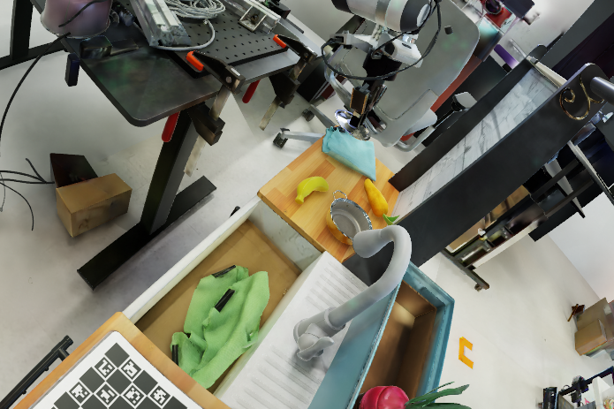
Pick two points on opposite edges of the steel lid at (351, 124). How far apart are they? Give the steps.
Physical size ≈ 9.7 cm
Edge pixels: (335, 111), (369, 139)
Apparent size = √((369 − 335)² + (139 − 111)²) = 44 px
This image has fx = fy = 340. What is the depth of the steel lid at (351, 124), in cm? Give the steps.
Depth = focal length × physical size / apparent size = 340 × 9.7 / 44 = 75.0 cm
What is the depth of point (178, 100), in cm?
43.4
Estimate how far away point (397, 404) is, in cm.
28.2
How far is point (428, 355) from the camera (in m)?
0.373
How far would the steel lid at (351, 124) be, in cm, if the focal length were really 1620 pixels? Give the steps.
Depth = focal length × physical size / apparent size = 1620 × 9.7 / 44 = 357.1 cm
